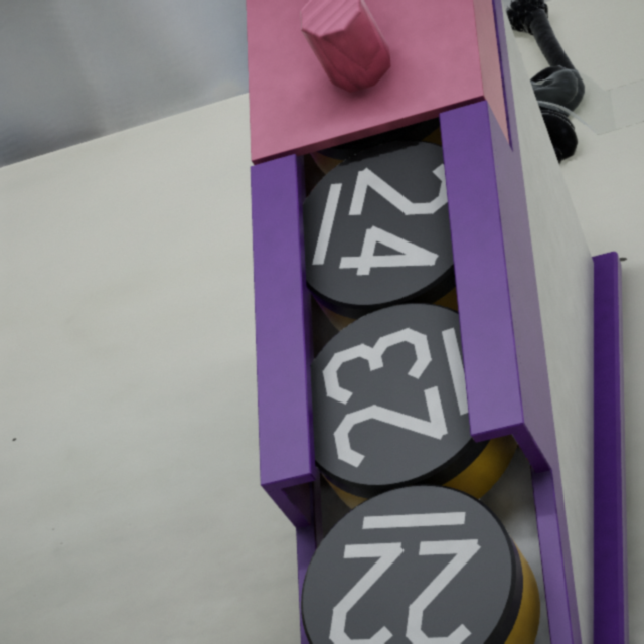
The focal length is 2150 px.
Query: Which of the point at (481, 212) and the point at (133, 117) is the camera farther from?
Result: the point at (133, 117)
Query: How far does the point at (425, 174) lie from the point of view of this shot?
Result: ~53.1 cm
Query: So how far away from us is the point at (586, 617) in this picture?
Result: ~48.9 cm
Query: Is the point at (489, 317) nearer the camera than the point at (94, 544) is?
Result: yes
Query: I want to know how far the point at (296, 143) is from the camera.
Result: ~54.2 cm
